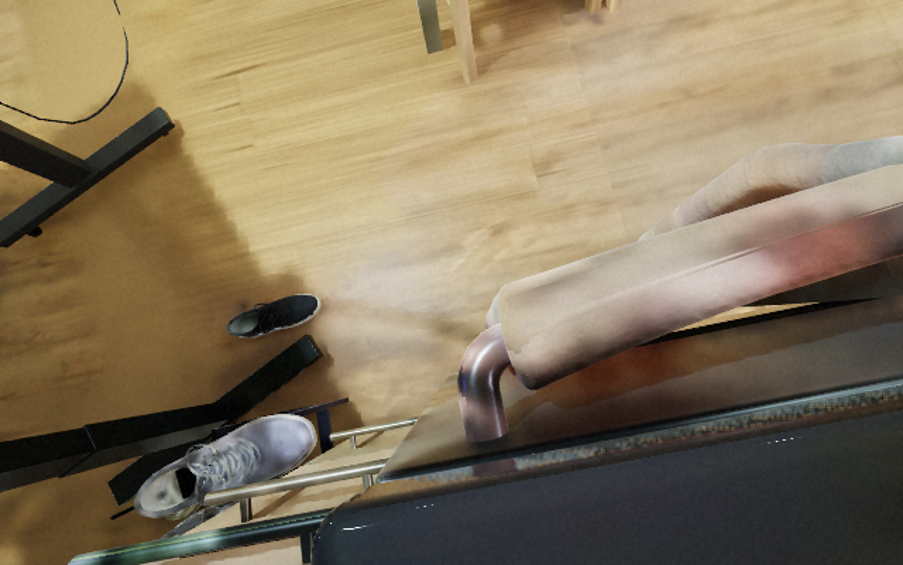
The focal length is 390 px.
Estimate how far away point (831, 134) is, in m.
1.041
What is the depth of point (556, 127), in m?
1.119
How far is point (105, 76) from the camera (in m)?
1.304
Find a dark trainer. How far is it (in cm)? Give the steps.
Pixel: (301, 314)
Endpoints: (227, 329), (320, 302)
Apparent span = sqrt((320 - 227)**2 + (329 - 302)**2) = 97 px
Actual span ~ 24.4 cm
Distance = focal length * actual span / apparent span = 390 * 24.4 / 97 = 98.1 cm
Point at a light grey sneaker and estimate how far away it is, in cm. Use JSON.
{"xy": [162, 493], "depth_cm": 68.2}
